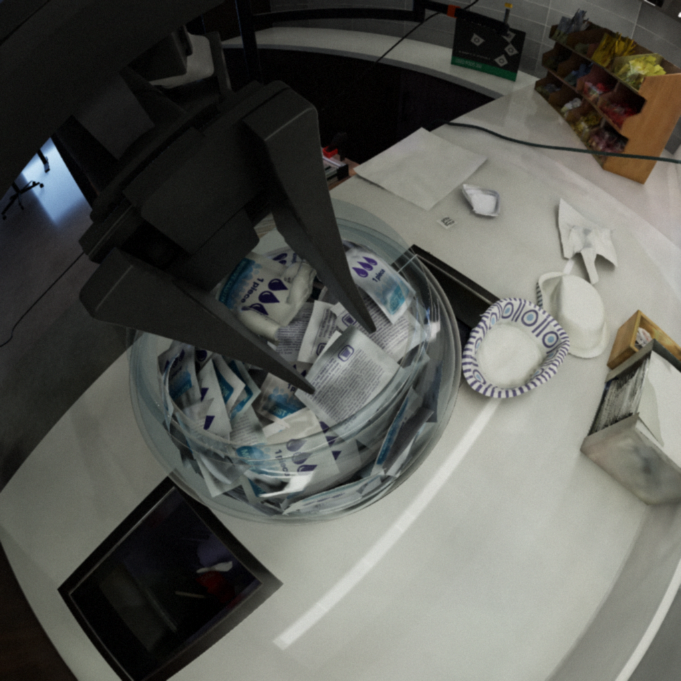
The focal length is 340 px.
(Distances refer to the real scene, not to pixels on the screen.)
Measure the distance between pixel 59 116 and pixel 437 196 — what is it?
2.059 ft

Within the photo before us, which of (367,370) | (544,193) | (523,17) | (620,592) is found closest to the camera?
(367,370)

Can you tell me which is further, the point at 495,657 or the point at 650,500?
the point at 650,500

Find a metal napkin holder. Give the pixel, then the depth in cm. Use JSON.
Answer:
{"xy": [654, 476], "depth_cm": 25.9}

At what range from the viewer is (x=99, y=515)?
324 millimetres

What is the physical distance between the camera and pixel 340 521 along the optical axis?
1.085 ft

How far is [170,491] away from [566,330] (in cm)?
56.8

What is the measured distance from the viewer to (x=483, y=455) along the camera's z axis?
0.359 m

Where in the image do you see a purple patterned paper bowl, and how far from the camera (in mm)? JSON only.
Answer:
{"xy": [515, 356], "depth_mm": 417}

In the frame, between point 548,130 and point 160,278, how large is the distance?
46.77 inches

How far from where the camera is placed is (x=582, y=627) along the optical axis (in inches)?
9.13

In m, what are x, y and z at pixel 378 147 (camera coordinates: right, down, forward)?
(0.204, -1.029, 1.607)

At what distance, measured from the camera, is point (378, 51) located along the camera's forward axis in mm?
1214

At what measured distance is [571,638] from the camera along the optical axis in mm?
228

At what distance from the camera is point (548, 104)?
0.928m

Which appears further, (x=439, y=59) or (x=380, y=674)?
(x=439, y=59)

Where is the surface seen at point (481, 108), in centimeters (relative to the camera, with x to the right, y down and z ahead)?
(44.5, -72.9, 83.4)

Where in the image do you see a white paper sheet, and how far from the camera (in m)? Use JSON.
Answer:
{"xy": [427, 183], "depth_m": 0.607}

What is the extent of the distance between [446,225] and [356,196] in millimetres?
173

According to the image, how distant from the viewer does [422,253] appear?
510 mm
